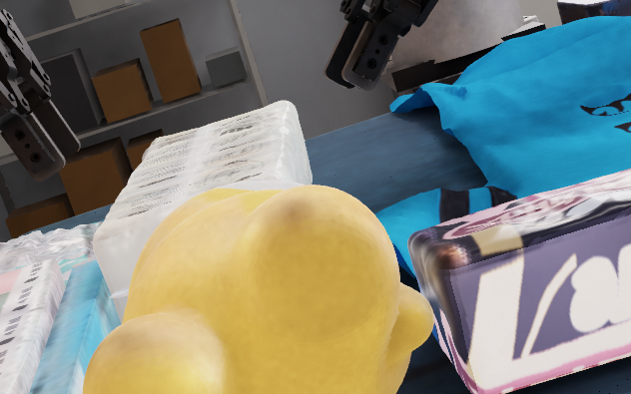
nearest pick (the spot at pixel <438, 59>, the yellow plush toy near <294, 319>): yellow plush toy near <294, 319>
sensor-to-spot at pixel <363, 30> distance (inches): 25.8
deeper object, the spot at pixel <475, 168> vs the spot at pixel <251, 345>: spot at pixel <475, 168>
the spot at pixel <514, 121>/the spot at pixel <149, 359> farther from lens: spot at pixel <514, 121>
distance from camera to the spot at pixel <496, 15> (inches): 45.6
